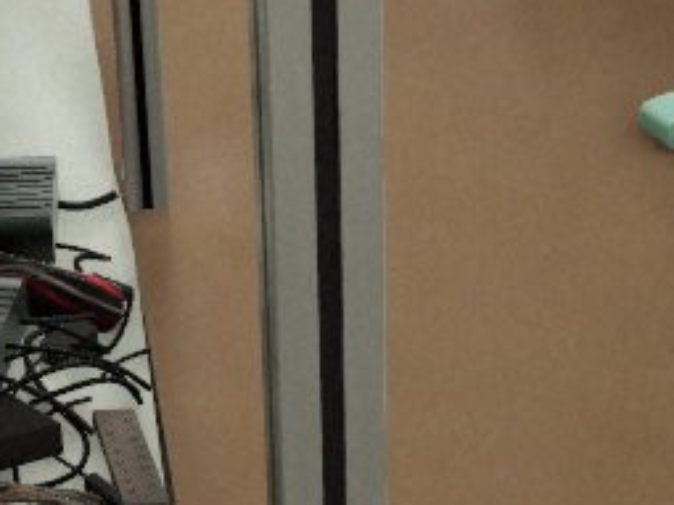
What's the distance between the spot at pixel (218, 3) and the mint green phone charger at (672, 109) in feet?
1.6 feet
Can you tell how far the spot at pixel (273, 115) is from the camera in feet?
3.1 feet
What's the camera's distance to the spot at pixel (458, 35) in feet?
8.4 feet
Please verify whether the lens is less than 3.9 feet from the mint green phone charger at (672, 109). Return a boolean.
false
Say the depth of the spot at pixel (633, 286). (Unit: feet)
7.3 feet
